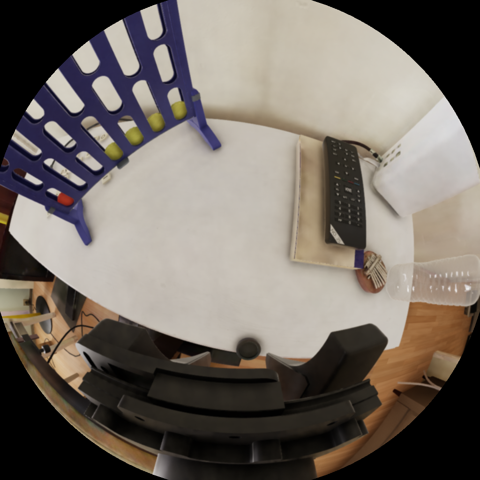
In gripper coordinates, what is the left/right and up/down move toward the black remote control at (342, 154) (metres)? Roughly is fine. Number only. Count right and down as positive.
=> [0.14, -0.21]
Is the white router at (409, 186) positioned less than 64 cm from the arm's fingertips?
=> Yes.
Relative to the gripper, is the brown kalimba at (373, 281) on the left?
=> No.
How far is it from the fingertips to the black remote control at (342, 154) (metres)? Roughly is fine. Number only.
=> 0.27
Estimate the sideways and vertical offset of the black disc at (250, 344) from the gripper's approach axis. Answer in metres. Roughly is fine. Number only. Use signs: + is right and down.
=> [0.01, 0.04]
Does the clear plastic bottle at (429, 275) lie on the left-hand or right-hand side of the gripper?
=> right
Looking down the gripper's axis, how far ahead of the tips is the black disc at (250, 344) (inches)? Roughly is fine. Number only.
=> 2
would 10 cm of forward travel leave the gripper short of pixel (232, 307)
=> No.
